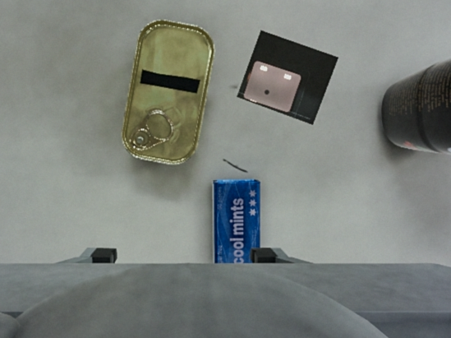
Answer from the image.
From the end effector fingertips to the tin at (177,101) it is 0.120 m.
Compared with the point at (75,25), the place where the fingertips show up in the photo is lower.
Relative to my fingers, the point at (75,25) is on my left.
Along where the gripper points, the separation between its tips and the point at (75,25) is 0.129 m.
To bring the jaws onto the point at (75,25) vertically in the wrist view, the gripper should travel 0.158 m up.
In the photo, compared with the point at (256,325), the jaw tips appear higher.
